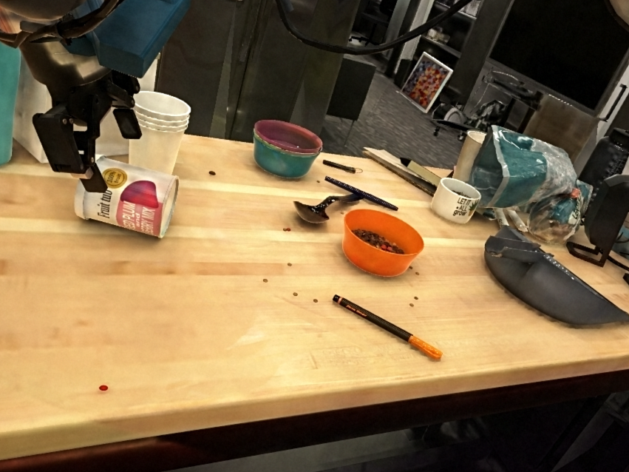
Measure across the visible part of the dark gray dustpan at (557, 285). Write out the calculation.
Physical size ~ 7.4 cm
Opposite edges: (538, 310), (569, 270)
Size in pixels = sqrt((569 - 538)**2 + (310 - 270)**2) = 51 px
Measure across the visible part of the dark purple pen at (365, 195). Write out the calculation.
Physical size ~ 13.9 cm
Opposite edges: (325, 178), (397, 209)
Size in pixels = sqrt((397 - 325)**2 + (209 - 178)**2) = 78 px
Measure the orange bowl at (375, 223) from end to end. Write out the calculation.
Physical size ~ 10.5 cm
Opposite edges: (343, 229), (415, 257)
Size in pixels = sqrt((415 - 343)**2 + (257 - 229)**2) = 77 px
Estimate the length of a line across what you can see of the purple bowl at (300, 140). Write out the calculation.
Physical size ~ 12.0 cm
Opposite edges: (254, 125), (320, 147)
Size in pixels = sqrt((320 - 254)**2 + (147 - 125)**2) = 70 px
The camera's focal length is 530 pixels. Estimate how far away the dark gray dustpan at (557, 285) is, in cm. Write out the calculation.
Depth = focal length * physical size / size in pixels = 530 * 7.4 / 51 = 76.9 cm
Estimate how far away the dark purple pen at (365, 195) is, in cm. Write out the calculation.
Depth = focal length * physical size / size in pixels = 530 * 13.9 / 78 = 94.4 cm
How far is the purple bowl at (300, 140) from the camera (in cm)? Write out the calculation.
Depth = focal length * physical size / size in pixels = 530 * 12.0 / 70 = 90.9 cm
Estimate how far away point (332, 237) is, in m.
0.789
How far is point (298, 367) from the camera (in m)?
0.538
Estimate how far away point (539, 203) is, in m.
1.053
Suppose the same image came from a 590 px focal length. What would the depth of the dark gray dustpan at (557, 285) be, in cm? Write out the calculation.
Depth = focal length * physical size / size in pixels = 590 * 7.4 / 51 = 85.6 cm
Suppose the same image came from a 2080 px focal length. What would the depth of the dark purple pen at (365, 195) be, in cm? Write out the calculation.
Depth = focal length * physical size / size in pixels = 2080 * 13.9 / 78 = 370.7 cm
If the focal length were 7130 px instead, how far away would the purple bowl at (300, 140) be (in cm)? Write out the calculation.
Depth = focal length * physical size / size in pixels = 7130 * 12.0 / 70 = 1222.3 cm
